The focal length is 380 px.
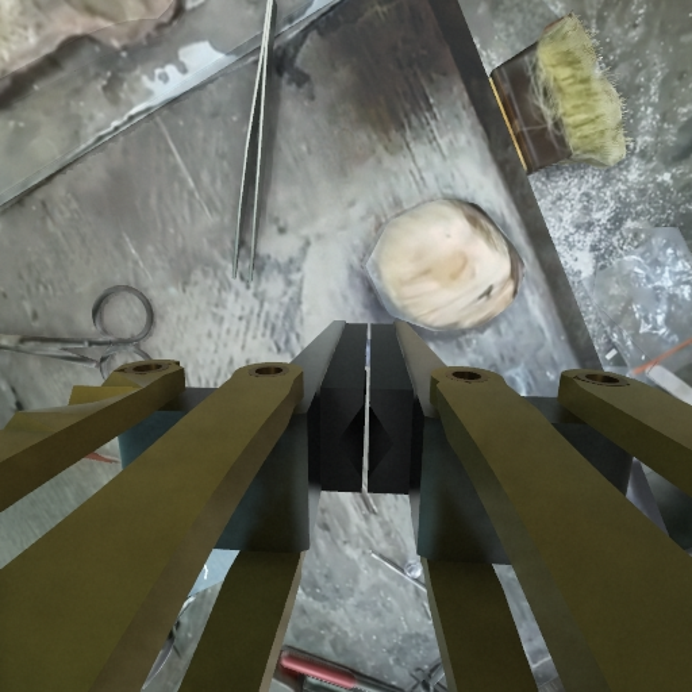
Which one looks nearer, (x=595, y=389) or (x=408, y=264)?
(x=595, y=389)

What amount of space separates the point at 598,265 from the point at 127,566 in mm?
333

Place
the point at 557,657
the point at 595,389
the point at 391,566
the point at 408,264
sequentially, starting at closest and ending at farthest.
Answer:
the point at 557,657 → the point at 595,389 → the point at 408,264 → the point at 391,566

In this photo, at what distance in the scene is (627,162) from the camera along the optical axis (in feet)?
0.878

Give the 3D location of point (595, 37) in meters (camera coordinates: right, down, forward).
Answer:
(0.168, -0.208, 0.256)

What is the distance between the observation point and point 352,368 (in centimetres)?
7.7

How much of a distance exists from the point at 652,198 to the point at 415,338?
0.921 ft

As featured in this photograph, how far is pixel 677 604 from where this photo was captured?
0.018m

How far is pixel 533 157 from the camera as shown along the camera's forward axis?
0.255 m

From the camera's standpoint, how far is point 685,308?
0.915 feet

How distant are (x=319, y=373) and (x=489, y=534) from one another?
3.7 centimetres

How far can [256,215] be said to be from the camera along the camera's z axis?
0.180 meters

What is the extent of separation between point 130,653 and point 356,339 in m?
0.089

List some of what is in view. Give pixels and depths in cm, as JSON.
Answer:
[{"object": "clear plastic bag", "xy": [637, 291], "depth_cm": 27.9}, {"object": "brush", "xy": [541, 111], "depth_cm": 25.0}, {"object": "scissors", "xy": [54, 345], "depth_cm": 20.1}, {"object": "metal tweezers", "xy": [264, 61], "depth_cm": 16.2}, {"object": "red handled file", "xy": [302, 660], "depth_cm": 22.2}]

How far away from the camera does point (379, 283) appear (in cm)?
17.1

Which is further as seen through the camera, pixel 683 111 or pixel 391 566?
pixel 683 111

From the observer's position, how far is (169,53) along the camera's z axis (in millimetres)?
169

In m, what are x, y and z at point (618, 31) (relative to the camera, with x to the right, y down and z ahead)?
(0.182, -0.210, 0.254)
